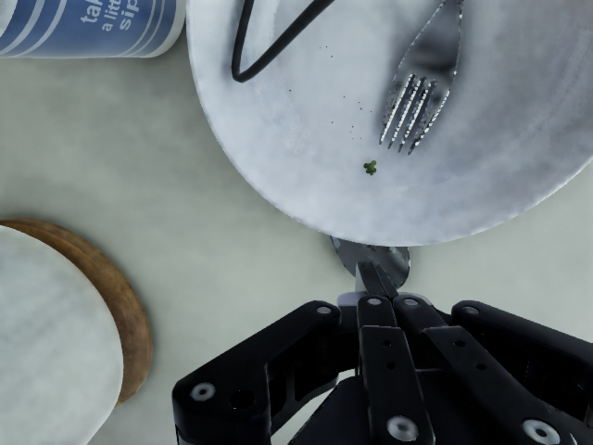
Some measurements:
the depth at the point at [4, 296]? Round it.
0.20 meters
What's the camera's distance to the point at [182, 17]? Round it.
0.20 meters
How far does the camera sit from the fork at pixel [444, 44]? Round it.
0.16 meters
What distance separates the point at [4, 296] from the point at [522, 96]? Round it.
0.29 meters
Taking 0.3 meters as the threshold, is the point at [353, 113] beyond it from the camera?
no
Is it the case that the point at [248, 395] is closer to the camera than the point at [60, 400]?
yes
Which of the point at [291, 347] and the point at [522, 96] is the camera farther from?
the point at [522, 96]
